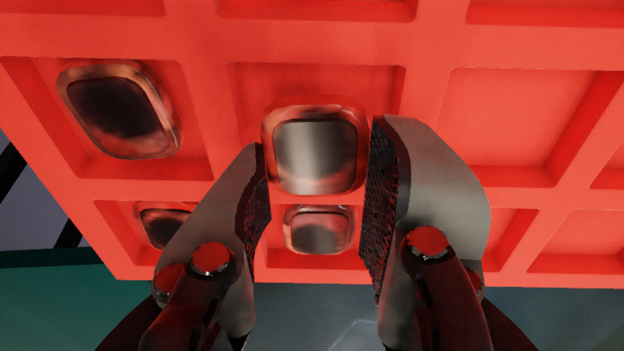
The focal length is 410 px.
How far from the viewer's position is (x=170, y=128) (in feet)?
0.453

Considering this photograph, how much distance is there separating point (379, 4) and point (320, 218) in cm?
9.0

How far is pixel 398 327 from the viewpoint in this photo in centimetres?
9.8

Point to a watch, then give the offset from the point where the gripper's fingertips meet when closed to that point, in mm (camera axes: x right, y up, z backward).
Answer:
(314, 145), offset (-1, 0, 11)

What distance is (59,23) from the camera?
10.7 centimetres

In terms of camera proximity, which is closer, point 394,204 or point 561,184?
point 394,204

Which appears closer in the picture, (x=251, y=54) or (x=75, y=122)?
(x=251, y=54)

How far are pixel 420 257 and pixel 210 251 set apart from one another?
4.2 cm

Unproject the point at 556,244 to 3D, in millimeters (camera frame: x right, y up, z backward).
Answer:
(123, -35, -204)

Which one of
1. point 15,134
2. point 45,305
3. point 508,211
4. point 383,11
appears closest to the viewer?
point 383,11

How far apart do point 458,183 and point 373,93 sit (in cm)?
6.1

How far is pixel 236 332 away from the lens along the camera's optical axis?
0.101m

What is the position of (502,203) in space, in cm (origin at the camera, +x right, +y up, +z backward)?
(7.6, -1.1, -16.1)

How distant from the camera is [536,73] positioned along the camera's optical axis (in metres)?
0.131

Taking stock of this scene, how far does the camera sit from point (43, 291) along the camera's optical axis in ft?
1.376

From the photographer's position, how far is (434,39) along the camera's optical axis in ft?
0.358

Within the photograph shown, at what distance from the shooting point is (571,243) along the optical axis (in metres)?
0.203

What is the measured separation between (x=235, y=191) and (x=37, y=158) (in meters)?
0.087
